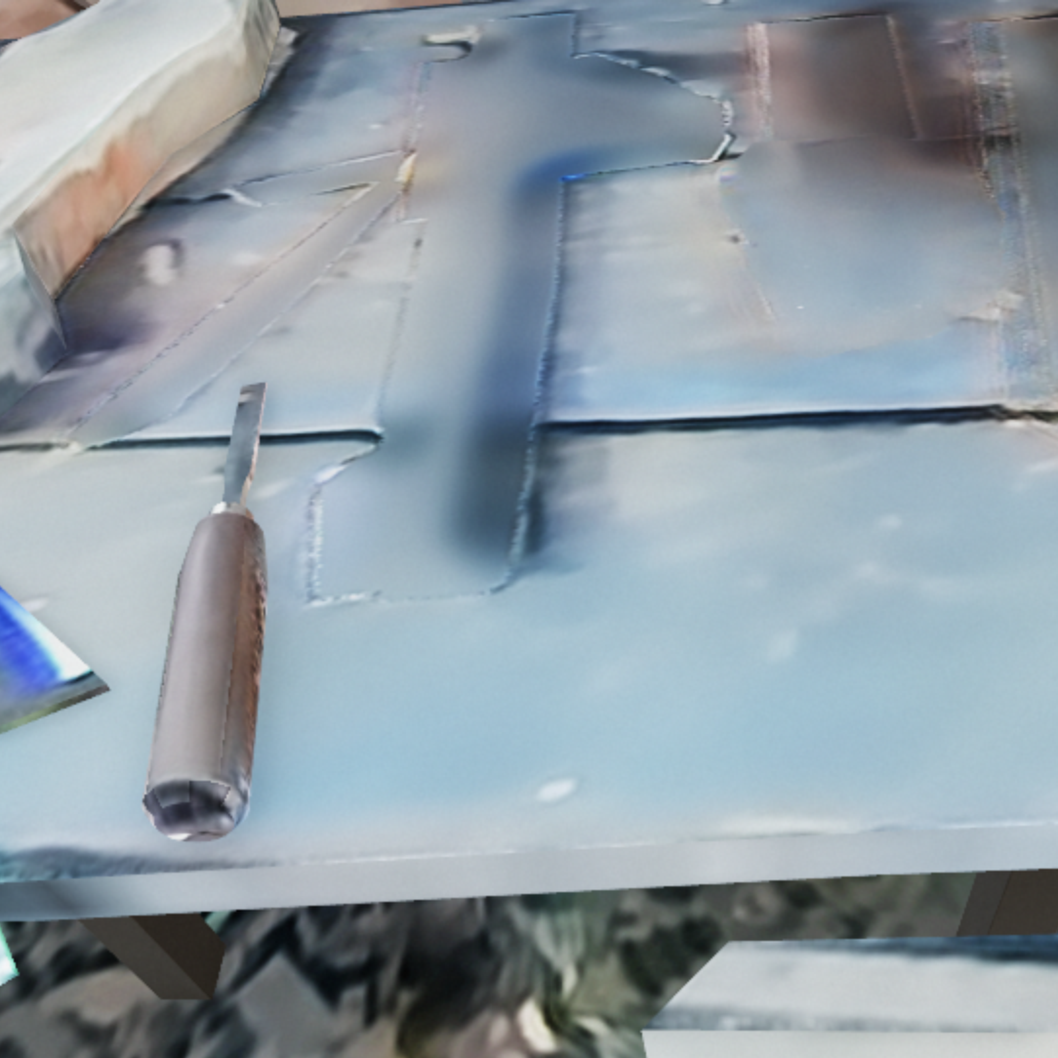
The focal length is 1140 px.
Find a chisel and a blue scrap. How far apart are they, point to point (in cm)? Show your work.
Chisel: pixel (223, 594), depth ≈ 41.6 cm
Blue scrap: pixel (16, 690), depth ≈ 43.6 cm
Difference in the image plane ≈ 9.3 cm
Depth difference = 43.6 − 41.6 = 2.0 cm
Straight-line distance = √(difference in the image plane² + depth difference²) = √(9.3² + 2.0²) = 9.5 cm
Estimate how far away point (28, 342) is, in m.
0.560
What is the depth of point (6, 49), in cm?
75.3
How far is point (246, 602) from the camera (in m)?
0.420
